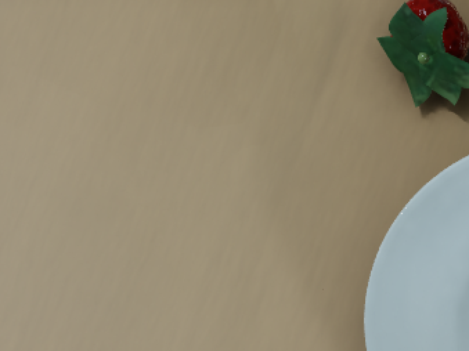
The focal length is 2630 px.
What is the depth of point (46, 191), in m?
1.10
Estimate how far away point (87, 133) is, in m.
1.11
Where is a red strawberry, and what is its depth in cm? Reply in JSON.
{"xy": [414, 51], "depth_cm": 109.7}
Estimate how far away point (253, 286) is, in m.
1.09
